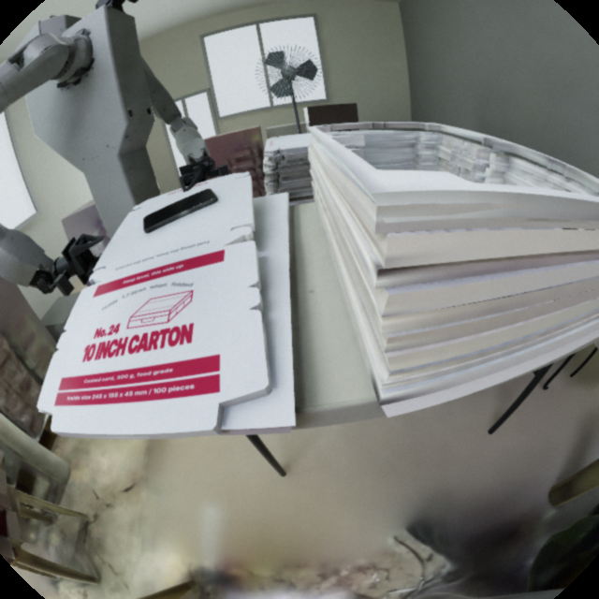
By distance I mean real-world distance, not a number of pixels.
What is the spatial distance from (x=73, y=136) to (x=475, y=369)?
1042 millimetres

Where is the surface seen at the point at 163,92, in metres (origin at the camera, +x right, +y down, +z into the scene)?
(-0.542, -0.825, 0.758)

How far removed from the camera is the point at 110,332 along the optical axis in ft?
1.002

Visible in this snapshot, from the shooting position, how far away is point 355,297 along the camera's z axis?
0.298m

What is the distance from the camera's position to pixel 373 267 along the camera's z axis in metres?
0.154

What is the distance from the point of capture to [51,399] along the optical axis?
23.6 cm

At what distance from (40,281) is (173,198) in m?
0.404

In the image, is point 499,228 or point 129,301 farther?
point 129,301

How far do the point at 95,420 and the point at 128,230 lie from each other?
444 mm

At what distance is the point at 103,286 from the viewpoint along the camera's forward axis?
1.252ft

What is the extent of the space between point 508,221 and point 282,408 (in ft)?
0.764

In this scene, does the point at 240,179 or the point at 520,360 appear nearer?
the point at 520,360

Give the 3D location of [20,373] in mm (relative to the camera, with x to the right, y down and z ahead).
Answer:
(-1399, 373, 797)

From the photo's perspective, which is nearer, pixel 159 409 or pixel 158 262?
pixel 159 409

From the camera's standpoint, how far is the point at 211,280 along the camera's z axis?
347mm

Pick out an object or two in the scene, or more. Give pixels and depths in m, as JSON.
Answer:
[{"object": "white printed box blank", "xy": [123, 372], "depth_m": 0.260}]

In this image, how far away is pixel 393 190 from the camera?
0.123m

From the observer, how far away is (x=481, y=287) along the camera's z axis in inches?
6.11
